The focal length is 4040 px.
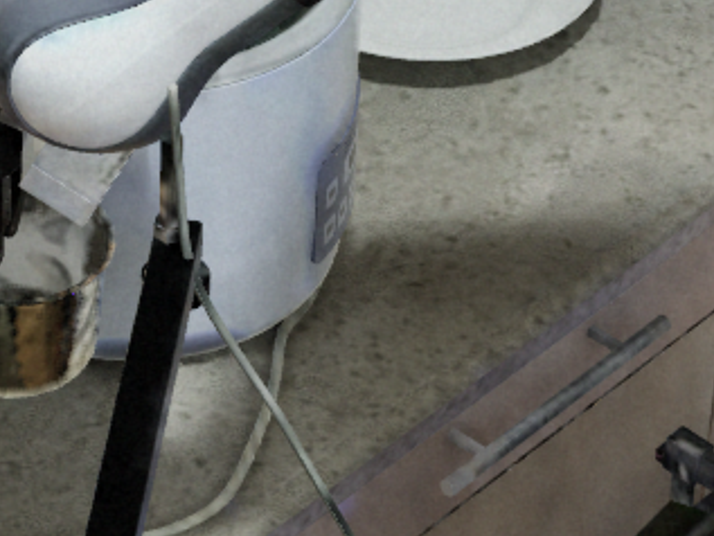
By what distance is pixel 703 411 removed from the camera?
2655mm

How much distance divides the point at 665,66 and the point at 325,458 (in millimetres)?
424

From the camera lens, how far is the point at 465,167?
2444 millimetres

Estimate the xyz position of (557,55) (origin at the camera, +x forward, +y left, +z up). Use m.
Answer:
(2.534, -0.126, 0.134)

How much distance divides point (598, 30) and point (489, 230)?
0.21 metres

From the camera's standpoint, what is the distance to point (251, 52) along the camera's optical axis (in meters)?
2.17

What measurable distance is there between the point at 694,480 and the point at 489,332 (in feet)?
0.48

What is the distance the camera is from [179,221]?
1697 mm

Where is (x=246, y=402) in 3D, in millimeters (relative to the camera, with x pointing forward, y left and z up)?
(2277, 62, -76)

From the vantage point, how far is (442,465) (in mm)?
2408

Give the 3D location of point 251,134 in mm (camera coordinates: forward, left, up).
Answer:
(2192, 58, 73)

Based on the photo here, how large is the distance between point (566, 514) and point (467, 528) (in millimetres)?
118

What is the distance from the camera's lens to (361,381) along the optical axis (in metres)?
2.29

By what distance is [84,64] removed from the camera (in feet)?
5.81

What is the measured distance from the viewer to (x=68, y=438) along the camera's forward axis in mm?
2248

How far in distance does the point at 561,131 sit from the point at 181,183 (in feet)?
2.68

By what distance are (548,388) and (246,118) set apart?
1.209 feet

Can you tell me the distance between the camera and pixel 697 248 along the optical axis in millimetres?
2535
